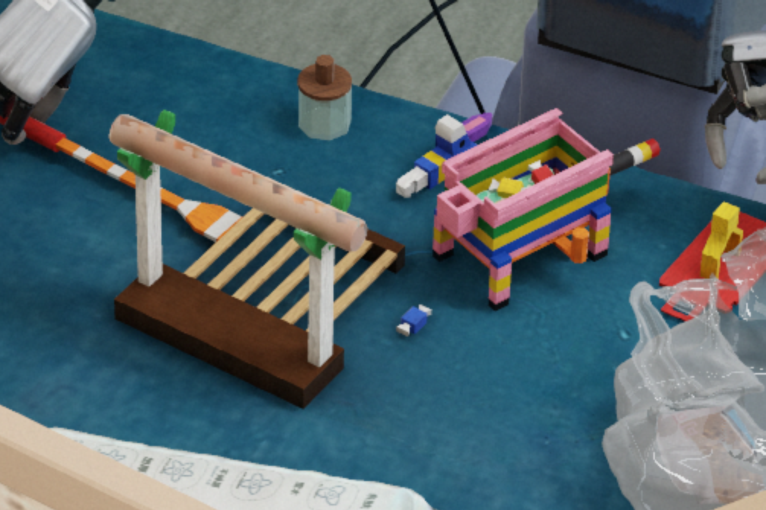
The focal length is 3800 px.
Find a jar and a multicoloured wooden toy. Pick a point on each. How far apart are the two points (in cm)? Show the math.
Jar: pixel (334, 113), depth ≈ 349.3 cm
Multicoloured wooden toy: pixel (562, 210), depth ≈ 333.4 cm
Gap across the image ≈ 21.9 cm
Depth gap = 349.3 - 333.4 = 15.9 cm
Total distance = sqrt(gap across the image^2 + depth gap^2) = sqrt(21.9^2 + 15.9^2) = 27.1 cm
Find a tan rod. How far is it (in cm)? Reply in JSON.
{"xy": [154, 137], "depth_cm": 321.2}
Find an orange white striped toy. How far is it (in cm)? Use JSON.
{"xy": [49, 139], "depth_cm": 348.0}
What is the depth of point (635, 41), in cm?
355.7
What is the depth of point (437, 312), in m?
3.339
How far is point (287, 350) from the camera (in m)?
3.267
